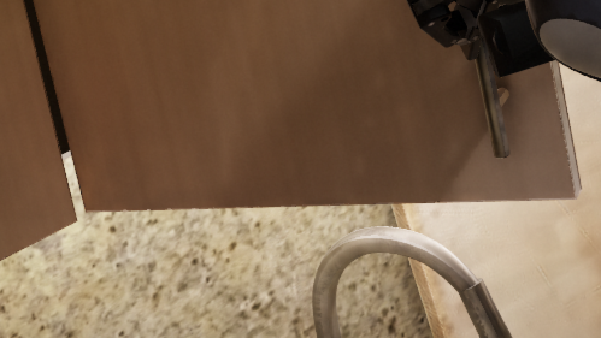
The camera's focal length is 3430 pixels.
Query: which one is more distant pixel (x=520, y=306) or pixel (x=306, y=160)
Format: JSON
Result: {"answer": "pixel (x=520, y=306)"}
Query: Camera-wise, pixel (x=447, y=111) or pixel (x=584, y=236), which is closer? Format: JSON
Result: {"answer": "pixel (x=447, y=111)"}
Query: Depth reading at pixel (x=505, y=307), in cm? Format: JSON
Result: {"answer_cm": 333}
